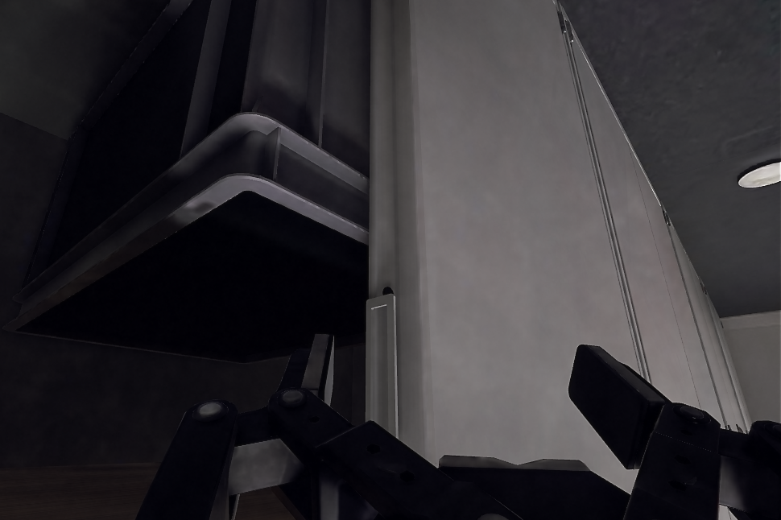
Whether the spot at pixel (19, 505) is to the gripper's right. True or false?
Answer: False
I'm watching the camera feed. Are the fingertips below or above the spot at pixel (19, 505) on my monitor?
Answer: Above
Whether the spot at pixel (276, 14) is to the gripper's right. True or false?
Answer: False
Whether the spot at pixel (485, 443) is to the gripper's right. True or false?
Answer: True
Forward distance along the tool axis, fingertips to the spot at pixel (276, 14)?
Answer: About 19.3 cm
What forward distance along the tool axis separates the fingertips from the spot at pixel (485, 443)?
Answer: About 8.9 cm
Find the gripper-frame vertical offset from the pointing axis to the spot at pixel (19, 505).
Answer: Down by 14.4 cm
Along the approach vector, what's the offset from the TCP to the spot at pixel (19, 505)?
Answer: About 7.0 cm
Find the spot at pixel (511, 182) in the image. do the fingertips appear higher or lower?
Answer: Lower
